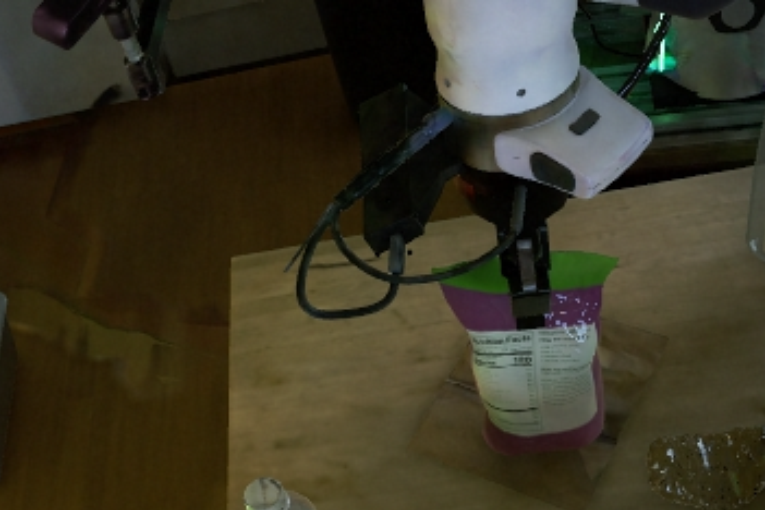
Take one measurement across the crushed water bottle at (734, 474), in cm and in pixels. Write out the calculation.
Real size ≈ 6.6 cm
Edge pixels: (728, 431), (739, 509)
Apparent size = sqrt((739 - 728)^2 + (509 - 431)^2) = 79 px
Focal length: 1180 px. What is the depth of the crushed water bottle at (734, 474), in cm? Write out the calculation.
Distance = focal length * real size / apparent size = 1180 * 6.6 / 79 = 98.6 cm
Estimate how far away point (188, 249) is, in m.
2.594
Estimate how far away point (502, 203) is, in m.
0.775
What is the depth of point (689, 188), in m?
1.177
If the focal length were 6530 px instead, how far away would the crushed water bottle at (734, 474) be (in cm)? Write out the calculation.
Distance = focal length * real size / apparent size = 6530 * 6.6 / 79 = 545.5 cm
